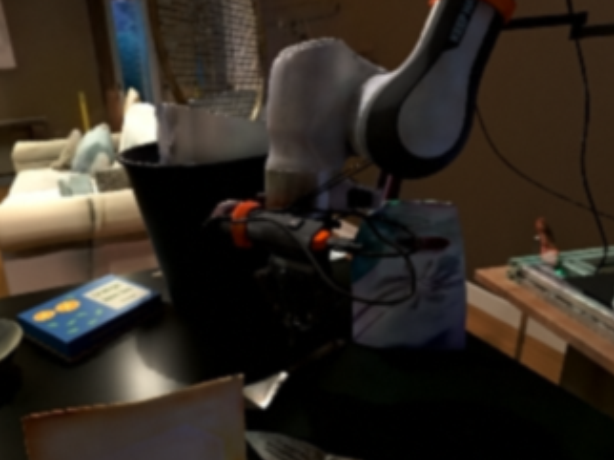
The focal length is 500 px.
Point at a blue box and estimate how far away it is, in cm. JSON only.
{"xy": [77, 336], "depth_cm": 72.6}
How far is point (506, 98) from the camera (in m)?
2.001
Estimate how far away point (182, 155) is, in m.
0.676
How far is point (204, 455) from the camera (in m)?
0.347
